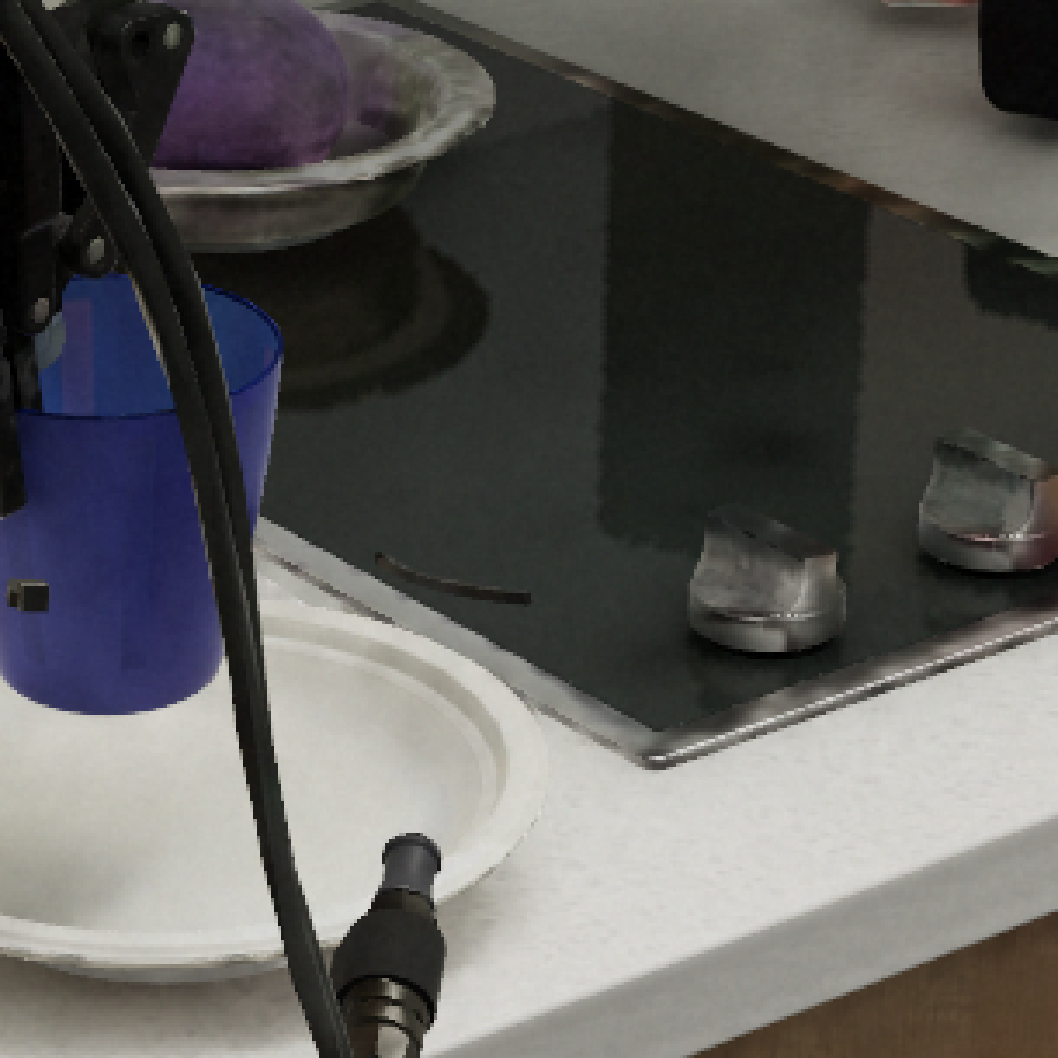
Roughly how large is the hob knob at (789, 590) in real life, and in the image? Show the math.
Physical size ≈ 4.0 cm
Endpoints: (694, 570), (846, 602)
Apparent size = √((846 - 694)² + (602 - 570)²) = 155 px
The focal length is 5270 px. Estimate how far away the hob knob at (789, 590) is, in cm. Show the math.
Distance from the camera = focal length × physical size / apparent size = 5270 × 4.0 / 155 = 136.0 cm
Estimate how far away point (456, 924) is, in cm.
123.0
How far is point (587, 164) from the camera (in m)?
1.643
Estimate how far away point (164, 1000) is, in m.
1.204
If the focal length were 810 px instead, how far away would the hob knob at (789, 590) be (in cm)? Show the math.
Distance from the camera = focal length × physical size / apparent size = 810 × 4.0 / 155 = 20.9 cm
